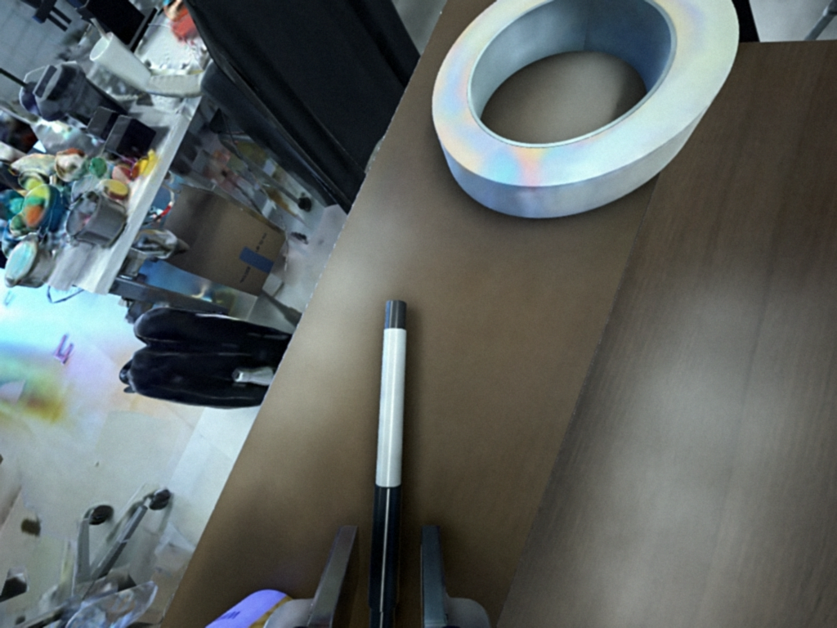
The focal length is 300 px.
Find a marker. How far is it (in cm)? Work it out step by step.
Position in the image: (385, 458)
Edge pixels: (388, 487), (395, 300)
Size in pixels = sqrt((395 - 388)**2 + (487 - 300)**2) = 187 px
Physical size ~ 8.0 cm
Distance from the camera = focal length * physical size / size in pixels = 300 * 8.0 / 187 = 12.8 cm
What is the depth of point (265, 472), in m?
0.157
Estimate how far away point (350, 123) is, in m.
0.867
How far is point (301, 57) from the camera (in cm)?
68.1
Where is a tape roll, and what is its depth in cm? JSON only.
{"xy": [503, 43], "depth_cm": 14.5}
